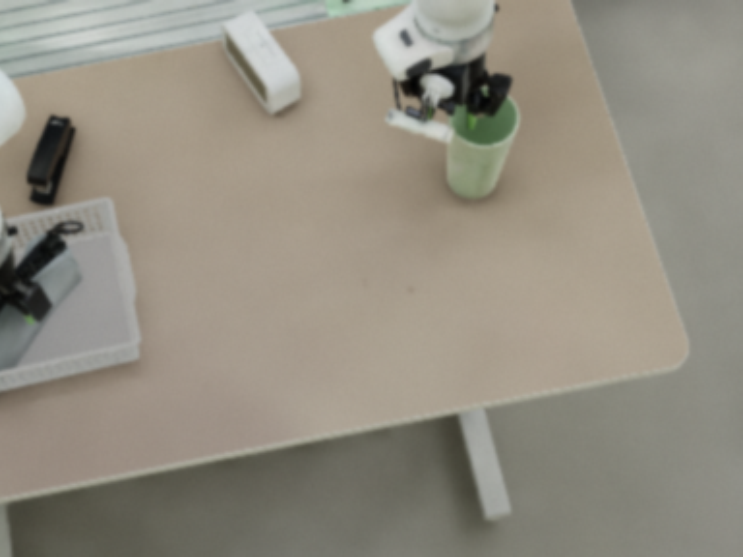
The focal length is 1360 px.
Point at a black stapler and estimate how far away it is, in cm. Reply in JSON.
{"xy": [60, 142], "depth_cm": 183.1}
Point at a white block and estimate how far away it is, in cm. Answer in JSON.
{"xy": [267, 62], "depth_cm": 182.8}
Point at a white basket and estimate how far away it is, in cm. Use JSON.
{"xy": [93, 343], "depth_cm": 174.9}
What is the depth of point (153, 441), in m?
1.692
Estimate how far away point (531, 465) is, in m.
2.561
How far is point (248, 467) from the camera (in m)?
2.591
